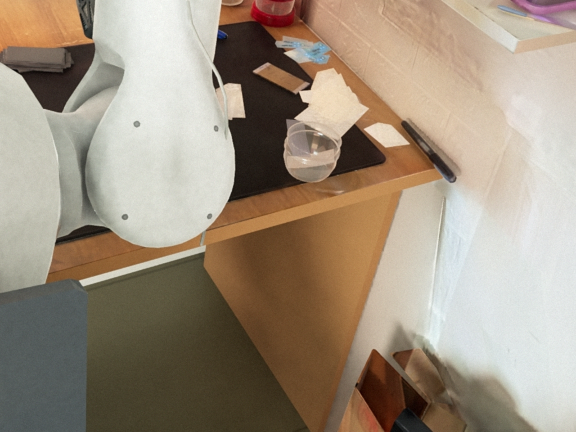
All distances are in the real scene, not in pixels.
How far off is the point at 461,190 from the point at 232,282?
85.2 centimetres

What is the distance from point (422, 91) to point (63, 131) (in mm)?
711

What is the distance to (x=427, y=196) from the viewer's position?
3.988 feet

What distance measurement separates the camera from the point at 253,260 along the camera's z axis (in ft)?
5.74

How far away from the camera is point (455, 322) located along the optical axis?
1224 mm

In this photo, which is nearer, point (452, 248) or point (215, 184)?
point (215, 184)

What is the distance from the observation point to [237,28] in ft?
4.43

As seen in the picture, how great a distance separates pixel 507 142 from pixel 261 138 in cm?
33.3

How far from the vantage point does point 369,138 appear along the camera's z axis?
118.0 centimetres

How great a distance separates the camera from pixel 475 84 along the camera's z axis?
107.7 cm

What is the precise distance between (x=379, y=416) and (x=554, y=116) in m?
0.60

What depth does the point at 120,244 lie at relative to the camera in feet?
3.10

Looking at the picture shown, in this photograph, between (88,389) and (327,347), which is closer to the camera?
(327,347)

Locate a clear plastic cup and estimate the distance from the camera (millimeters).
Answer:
(309, 169), 1052 millimeters

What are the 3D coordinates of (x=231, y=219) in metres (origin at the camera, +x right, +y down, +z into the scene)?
(-0.070, 0.005, 1.005)

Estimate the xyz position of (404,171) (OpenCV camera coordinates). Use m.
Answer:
(0.163, -0.062, 1.132)

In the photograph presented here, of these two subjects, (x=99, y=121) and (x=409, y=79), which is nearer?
(x=99, y=121)

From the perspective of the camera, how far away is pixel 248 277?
1.79 meters
